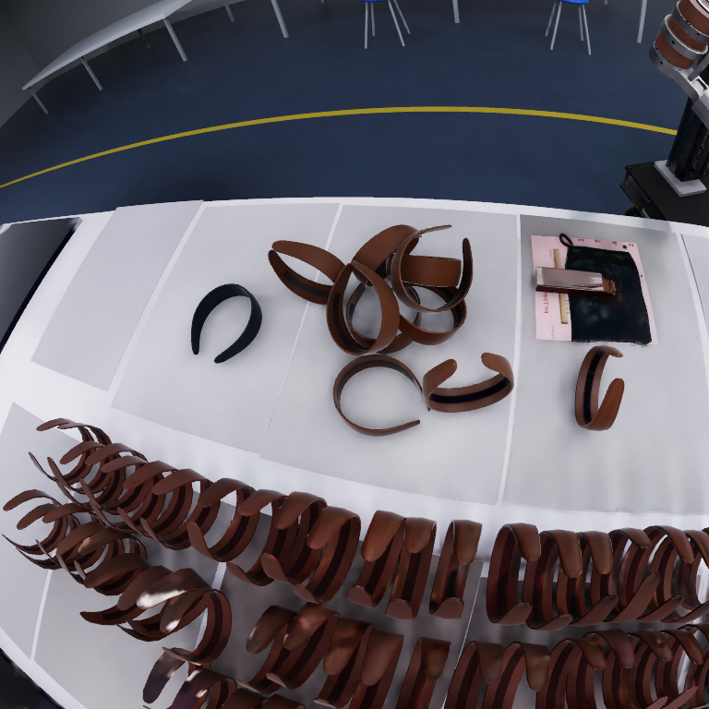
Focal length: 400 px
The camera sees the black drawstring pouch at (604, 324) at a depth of 59.5 centimeters.
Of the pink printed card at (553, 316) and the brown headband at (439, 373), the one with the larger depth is the pink printed card.
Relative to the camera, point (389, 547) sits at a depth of 52.4 centimeters.
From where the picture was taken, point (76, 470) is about 65.8 centimeters away.
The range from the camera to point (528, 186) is 169.4 centimeters.
